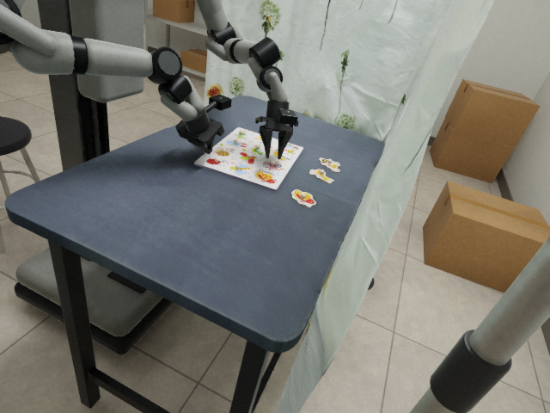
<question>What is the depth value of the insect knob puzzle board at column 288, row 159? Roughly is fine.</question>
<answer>roughly 101 cm</answer>
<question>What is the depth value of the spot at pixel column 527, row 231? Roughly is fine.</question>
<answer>roughly 179 cm</answer>
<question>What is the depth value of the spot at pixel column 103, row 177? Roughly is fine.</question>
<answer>roughly 77 cm</answer>
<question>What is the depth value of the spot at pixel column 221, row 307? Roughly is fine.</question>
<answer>roughly 55 cm</answer>
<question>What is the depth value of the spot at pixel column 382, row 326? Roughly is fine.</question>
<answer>roughly 156 cm</answer>
